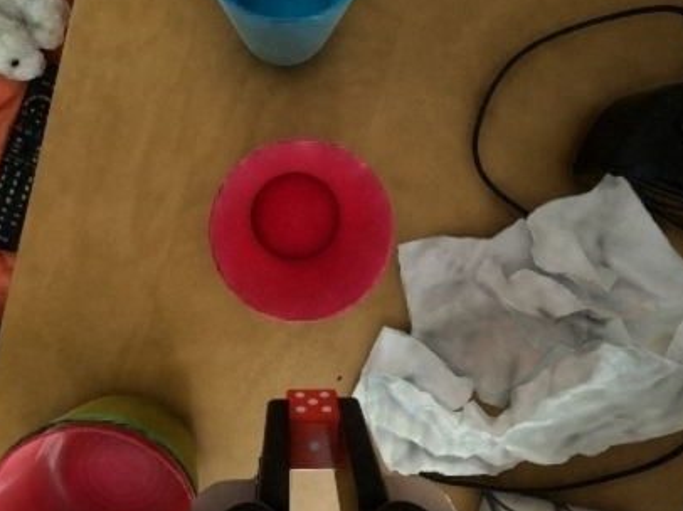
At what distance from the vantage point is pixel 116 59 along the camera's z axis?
7.75 inches

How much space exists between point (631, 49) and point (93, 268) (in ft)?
1.172

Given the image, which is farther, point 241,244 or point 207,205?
point 207,205

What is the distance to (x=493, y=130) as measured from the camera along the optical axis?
0.796 feet

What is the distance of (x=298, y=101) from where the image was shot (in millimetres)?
219

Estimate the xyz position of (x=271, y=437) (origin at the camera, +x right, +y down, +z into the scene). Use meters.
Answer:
(-0.018, 0.042, 0.090)

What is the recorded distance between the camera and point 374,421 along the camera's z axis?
0.256 metres

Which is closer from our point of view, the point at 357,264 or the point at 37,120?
the point at 357,264

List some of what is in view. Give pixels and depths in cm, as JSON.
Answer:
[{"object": "bowl", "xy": [170, 436], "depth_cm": 21.4}, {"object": "red dice", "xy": [313, 426], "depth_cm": 10.0}, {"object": "red cup", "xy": [313, 232], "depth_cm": 23.5}, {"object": "white crumpled tissues", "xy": [613, 343], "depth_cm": 18.4}]

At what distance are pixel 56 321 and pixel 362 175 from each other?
213 mm

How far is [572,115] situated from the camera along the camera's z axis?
0.249m

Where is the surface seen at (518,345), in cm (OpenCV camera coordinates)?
(9.6, 4.9, 23.4)

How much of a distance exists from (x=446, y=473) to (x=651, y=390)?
0.398ft

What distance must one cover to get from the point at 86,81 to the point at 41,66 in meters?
0.216

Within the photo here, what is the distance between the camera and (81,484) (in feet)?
0.774

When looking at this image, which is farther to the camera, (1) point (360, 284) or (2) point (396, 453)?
(2) point (396, 453)

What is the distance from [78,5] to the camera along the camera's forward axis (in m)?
0.188

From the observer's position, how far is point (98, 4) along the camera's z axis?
0.622 ft
